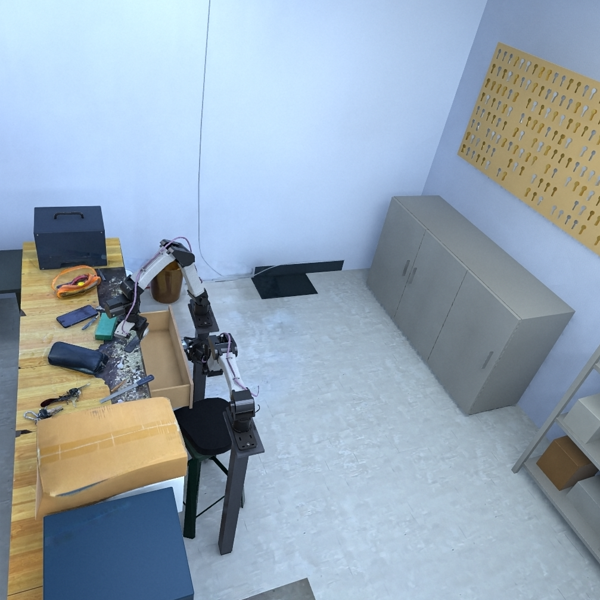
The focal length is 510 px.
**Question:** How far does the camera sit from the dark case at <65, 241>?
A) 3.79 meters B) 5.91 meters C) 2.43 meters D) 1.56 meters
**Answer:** C

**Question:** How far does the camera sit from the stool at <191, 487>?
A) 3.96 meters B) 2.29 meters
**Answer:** B

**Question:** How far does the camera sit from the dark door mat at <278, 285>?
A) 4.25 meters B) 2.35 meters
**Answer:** A

